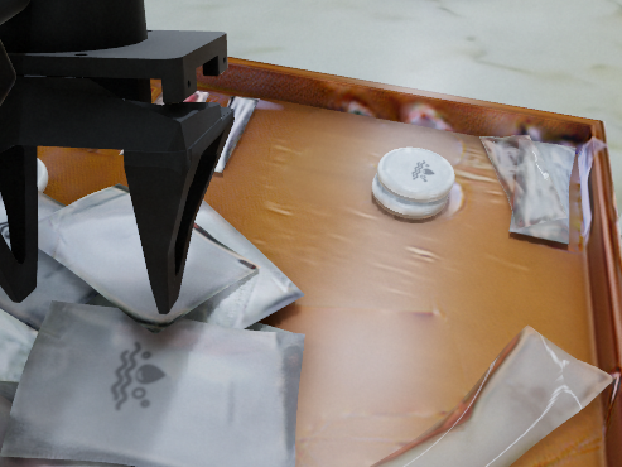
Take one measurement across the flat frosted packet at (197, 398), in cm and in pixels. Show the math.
True span ~ 11.1 cm
Edges: (20, 377), (297, 410)
Span in pixels = sqrt((297 - 20)**2 + (410 - 377)**2) = 279 px
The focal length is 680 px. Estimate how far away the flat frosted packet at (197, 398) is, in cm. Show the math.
Depth = focal length * true span / span in pixels = 680 * 11.1 / 279 = 27.1 cm
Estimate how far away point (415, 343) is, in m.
0.313
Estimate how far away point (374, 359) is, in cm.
30.6
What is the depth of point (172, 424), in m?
0.261
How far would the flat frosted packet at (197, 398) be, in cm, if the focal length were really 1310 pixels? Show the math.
Depth = focal length * true span / span in pixels = 1310 * 11.1 / 279 = 52.1 cm
